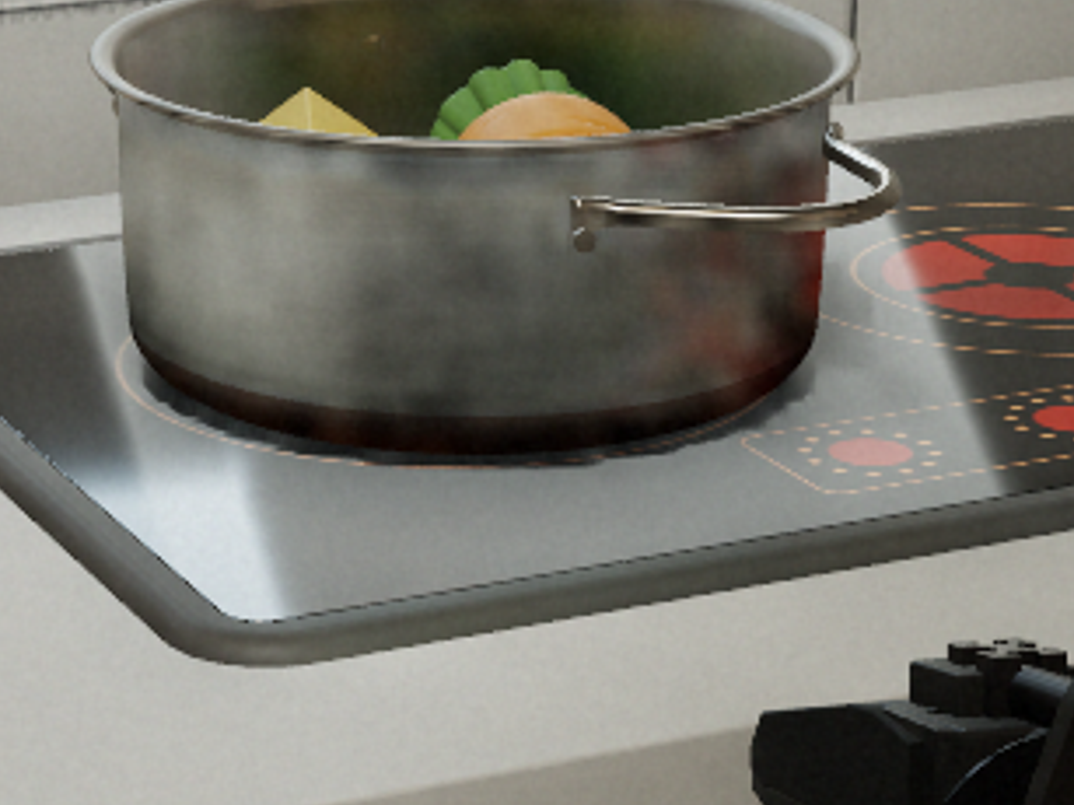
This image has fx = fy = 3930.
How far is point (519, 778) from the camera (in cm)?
49.1
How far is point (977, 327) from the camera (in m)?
0.65
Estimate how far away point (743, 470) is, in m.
0.59
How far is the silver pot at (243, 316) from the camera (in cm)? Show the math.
Physical size ≈ 11.9 cm
Edge pixels: (122, 210), (891, 210)
Size in pixels = 891 - 122 = 769 px
Distance = focal length * physical size / size in pixels = 3930 * 11.9 / 769 = 60.8 cm
